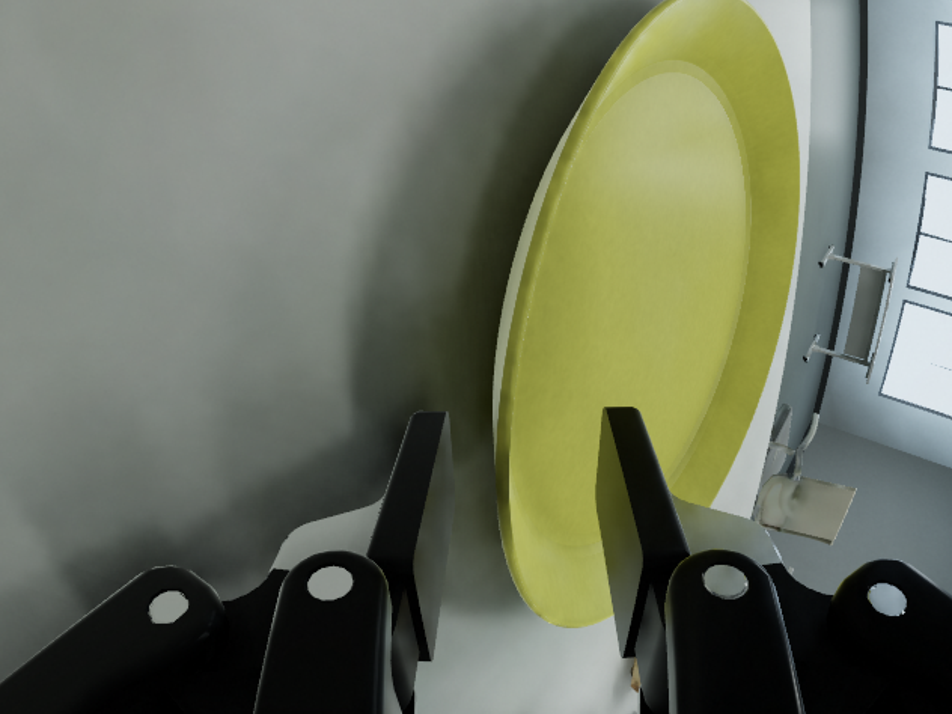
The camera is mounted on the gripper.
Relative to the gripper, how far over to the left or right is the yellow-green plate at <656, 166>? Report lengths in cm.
3.3 cm right
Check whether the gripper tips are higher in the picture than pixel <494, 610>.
yes
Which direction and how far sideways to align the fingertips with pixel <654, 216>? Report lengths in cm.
3.4 cm right
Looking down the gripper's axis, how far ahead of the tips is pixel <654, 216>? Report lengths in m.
about 0.057 m
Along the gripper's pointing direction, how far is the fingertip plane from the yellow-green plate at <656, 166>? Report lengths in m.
about 0.056 m
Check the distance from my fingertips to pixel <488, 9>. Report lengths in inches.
about 3.1 in
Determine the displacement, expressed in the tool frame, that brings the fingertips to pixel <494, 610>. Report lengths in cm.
0.8 cm left, 6.6 cm down, 1.7 cm forward
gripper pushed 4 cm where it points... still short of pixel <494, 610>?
no
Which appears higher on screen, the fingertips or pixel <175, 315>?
pixel <175, 315>
